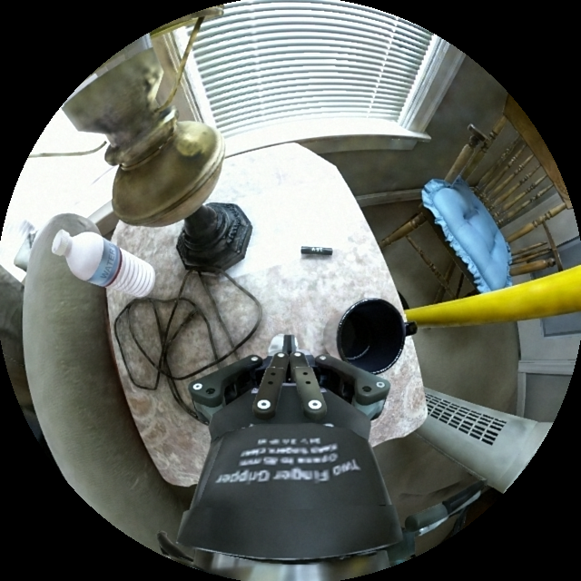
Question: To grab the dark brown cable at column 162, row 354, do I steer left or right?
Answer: Left, judging by the image.

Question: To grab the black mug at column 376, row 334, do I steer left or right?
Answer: Right, judging by the image.

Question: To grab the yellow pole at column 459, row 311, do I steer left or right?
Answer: Right, judging by the image.

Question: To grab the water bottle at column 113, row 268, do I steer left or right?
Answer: Left, judging by the image.

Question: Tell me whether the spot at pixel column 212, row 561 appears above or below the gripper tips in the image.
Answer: In the image, the spot at pixel column 212, row 561 is below the gripper tips.

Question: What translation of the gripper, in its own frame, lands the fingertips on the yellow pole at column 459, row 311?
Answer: Go 36.5 cm to the right, 2.4 cm down and 13.5 cm forward.

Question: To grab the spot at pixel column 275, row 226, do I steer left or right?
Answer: Left, judging by the image.

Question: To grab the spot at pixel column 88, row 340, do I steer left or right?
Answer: Left, judging by the image.

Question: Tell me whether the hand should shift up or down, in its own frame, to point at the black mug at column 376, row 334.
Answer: It's down.

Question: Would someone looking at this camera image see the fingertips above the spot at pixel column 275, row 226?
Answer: No.

